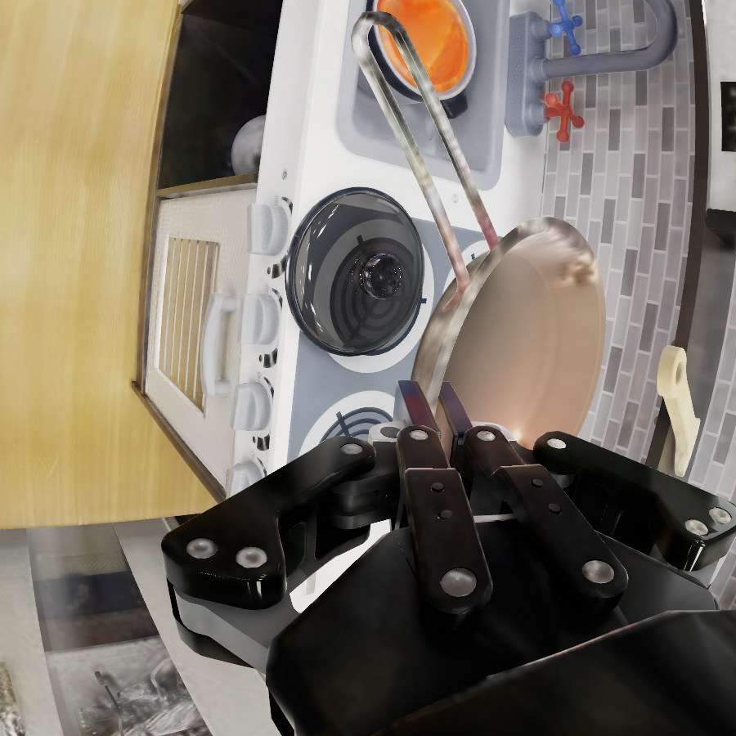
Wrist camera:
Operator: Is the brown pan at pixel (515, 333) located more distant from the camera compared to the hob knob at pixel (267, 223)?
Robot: No.
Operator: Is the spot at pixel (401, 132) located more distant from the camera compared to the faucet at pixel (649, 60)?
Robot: No.
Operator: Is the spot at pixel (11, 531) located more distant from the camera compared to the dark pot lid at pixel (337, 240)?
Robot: Yes.
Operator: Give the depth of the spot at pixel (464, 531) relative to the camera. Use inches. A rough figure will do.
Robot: Approximately 3 in.
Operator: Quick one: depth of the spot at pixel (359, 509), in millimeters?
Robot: That's 125 mm.
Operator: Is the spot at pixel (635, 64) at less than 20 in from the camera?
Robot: Yes.
